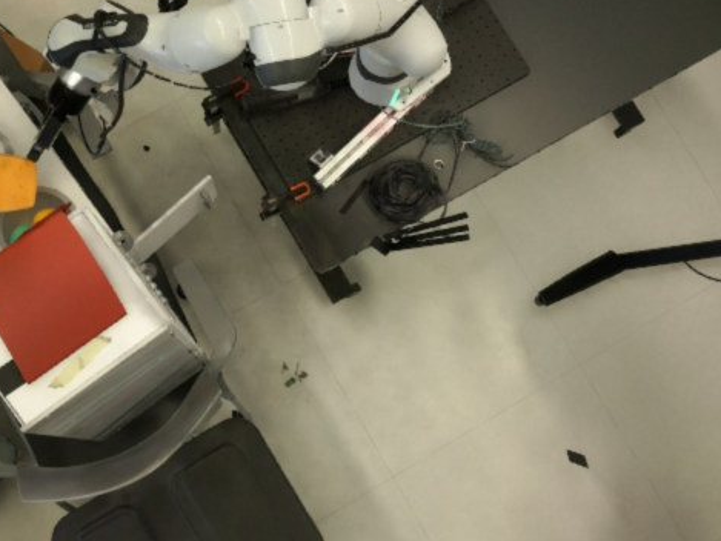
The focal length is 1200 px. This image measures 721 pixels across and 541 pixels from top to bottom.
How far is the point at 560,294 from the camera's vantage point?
324.9 cm

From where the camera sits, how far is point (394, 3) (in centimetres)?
213.4

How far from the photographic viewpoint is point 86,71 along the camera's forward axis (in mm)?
2193

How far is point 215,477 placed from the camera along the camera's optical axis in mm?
2945

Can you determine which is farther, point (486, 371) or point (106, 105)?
point (486, 371)

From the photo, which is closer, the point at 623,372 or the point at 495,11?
the point at 495,11

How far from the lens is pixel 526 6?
270.2cm

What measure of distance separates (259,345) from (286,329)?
8.6 centimetres

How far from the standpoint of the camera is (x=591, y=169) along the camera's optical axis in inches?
134.18

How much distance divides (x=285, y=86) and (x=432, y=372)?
145.0 cm

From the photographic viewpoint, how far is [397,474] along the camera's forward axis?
3244mm

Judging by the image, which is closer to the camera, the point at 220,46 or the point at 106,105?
the point at 220,46

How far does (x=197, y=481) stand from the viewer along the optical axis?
2.942 metres

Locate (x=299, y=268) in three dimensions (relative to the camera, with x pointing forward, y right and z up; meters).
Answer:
(3.323, -0.170, 0.006)

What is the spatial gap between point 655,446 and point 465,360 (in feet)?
1.897

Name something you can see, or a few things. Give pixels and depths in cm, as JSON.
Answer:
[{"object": "red cloth", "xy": [33, 275], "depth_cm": 201.9}, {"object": "door", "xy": [191, 202], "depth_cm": 258.6}]

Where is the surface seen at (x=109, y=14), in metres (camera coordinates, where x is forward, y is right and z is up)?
(2.122, -0.441, 0.451)

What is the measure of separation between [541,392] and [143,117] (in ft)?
4.424
